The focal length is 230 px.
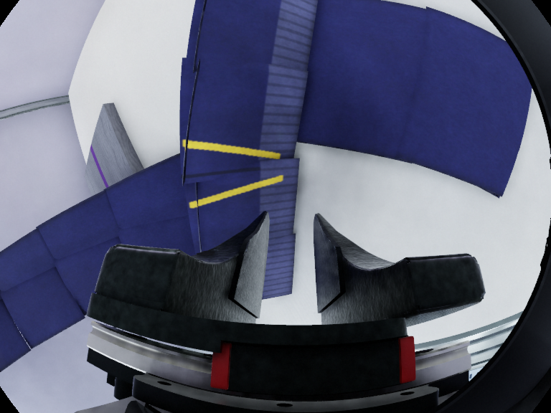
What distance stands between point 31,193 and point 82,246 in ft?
1.191

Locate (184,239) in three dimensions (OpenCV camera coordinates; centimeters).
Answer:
(-10.9, 3.9, 25.6)

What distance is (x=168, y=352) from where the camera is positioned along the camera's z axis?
0.032 metres

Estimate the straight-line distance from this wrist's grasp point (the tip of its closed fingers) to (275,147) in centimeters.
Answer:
5.1

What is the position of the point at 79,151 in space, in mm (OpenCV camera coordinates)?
(-504, -141, 417)

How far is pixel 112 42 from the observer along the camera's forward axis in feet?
0.761

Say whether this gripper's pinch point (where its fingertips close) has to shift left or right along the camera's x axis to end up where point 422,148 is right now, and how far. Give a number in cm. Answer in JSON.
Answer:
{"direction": "right", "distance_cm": 8.8}

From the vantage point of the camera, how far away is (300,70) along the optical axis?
140mm

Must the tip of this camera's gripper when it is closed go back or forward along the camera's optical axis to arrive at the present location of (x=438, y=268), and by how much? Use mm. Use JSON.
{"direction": "back", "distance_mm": 112}

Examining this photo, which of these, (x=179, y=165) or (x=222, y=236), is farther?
(x=179, y=165)

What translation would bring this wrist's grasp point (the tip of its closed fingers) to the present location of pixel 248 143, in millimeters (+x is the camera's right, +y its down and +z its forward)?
(-30, -46, 6)

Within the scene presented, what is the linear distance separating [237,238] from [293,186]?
92 mm

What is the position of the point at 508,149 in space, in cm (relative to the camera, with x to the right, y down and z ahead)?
(16.2, -4.0, 9.4)

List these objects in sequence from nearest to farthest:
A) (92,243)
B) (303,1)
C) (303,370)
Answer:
(303,370) → (303,1) → (92,243)

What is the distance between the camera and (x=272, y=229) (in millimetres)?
192

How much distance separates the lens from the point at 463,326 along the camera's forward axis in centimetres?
15.6

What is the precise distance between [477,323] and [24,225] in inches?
29.99

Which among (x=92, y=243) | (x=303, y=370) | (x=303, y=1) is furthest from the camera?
(x=92, y=243)

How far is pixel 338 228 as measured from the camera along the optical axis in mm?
186

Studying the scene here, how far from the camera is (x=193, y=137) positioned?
129 mm

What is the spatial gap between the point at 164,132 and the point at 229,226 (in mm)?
153

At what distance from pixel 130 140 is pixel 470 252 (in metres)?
0.422

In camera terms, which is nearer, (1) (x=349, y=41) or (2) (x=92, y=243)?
(1) (x=349, y=41)

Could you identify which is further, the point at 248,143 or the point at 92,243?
the point at 92,243

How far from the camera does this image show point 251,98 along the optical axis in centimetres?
13.4

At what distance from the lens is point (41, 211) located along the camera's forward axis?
0.311 m

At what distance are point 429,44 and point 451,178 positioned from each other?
0.317 feet
